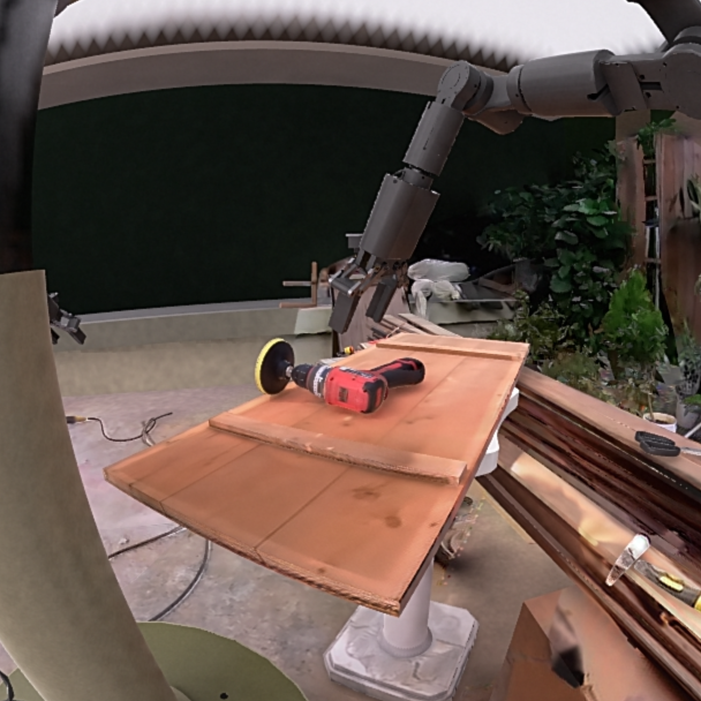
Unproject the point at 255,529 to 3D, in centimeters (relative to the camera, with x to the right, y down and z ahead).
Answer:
(-8.3, 15.4, 33.5)

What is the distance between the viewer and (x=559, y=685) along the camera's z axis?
36.0cm

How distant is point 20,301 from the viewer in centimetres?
23.2

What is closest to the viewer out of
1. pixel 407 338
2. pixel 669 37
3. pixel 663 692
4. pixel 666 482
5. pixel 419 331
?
pixel 669 37

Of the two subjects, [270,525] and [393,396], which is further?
[393,396]

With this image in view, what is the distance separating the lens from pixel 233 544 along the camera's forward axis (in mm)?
323

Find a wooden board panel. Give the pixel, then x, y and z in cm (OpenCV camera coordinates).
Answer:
[385,507], at (3.2, 14.5, 36.8)

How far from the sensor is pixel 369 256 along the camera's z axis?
50.2 cm

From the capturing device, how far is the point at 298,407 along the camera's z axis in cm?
63.2

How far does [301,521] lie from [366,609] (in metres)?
0.820

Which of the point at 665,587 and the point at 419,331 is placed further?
the point at 419,331

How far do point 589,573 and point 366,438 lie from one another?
0.369m

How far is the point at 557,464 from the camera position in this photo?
2.592 ft

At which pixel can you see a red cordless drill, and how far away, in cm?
[271, 362], 65.5 cm

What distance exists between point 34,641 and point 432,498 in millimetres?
397

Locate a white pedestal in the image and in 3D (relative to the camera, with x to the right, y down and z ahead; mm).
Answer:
(396, 653), at (101, 709, 808)

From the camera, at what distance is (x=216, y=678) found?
490mm

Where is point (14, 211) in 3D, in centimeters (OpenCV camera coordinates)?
(-24.4, -10.1, 22.6)

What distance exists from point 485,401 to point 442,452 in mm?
196

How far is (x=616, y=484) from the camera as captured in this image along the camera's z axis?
2.027 ft
